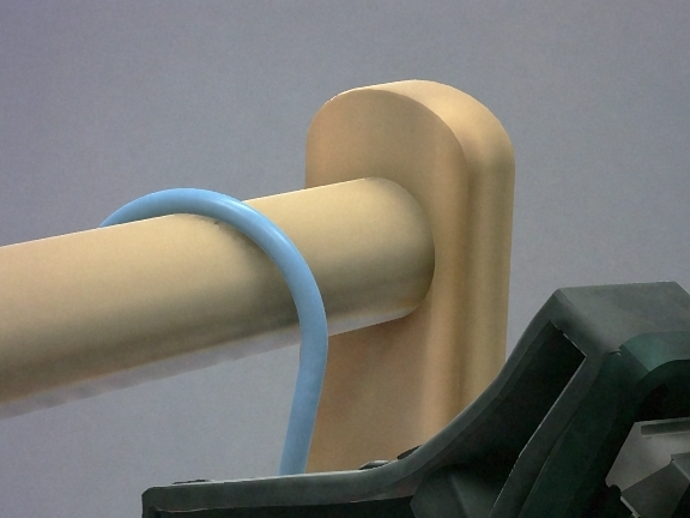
Input: How far into the scene is point (28, 450), counting from the camera, in centimetres?
Output: 87.4
Input: I'd like to know the distance between point (564, 392) and the blue hanger at (306, 307). Give it in centimetres.
Output: 18.4
Input: In this picture, how far from the camera is the blue hanger at (306, 307), in centimetres?
Output: 45.0
Input: Tell me which of point (564, 392) and point (513, 263) is more distant from the lens.
Output: point (513, 263)
Input: What's the range from the camera to point (247, 473), in centimetres?
Output: 82.0
Input: Give the depth of point (561, 315) relative to the camera. Give it in centimetres.
Output: 27.0
